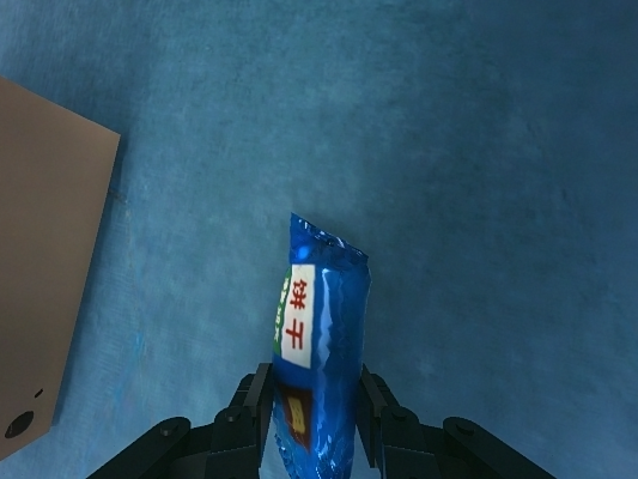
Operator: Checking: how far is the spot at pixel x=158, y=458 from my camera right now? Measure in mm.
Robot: 65 millimetres.
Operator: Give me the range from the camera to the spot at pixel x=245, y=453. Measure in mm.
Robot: 62 millimetres.
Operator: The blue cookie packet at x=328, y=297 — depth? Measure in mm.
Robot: 103 millimetres.
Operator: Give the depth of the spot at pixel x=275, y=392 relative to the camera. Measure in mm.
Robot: 127 millimetres.
